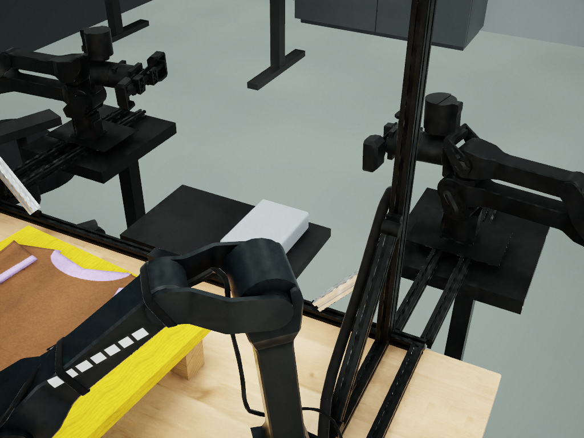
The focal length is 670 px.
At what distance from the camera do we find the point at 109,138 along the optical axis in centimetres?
162.7

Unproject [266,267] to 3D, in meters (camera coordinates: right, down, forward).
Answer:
(-0.021, 0.041, 0.561)

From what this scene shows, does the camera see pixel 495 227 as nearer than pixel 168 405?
No

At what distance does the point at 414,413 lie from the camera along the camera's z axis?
3.217 ft

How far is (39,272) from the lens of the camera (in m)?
1.068

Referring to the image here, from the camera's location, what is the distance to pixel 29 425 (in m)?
0.570

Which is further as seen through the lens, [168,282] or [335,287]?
[335,287]

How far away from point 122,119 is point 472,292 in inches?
40.29

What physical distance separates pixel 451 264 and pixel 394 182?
0.422 metres

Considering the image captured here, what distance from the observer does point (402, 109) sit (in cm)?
84.4

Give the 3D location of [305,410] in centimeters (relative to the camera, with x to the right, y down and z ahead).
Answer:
(2.0, 28.1, 98.2)

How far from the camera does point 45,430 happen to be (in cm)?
57.8

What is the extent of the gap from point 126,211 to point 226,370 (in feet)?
3.117

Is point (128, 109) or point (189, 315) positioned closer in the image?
point (189, 315)

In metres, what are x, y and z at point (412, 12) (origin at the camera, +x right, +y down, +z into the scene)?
(0.139, -0.238, 0.776)

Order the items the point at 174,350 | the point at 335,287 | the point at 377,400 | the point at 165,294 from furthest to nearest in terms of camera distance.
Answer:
the point at 335,287 > the point at 377,400 > the point at 174,350 > the point at 165,294

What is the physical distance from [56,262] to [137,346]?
22.86 inches

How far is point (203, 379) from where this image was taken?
103.0cm

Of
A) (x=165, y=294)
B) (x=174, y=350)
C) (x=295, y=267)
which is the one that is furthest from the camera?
(x=295, y=267)

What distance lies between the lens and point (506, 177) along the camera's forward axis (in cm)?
117.2

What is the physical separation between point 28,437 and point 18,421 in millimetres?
18

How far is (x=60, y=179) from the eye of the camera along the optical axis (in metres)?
2.082

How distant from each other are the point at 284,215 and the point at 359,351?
1.596 ft
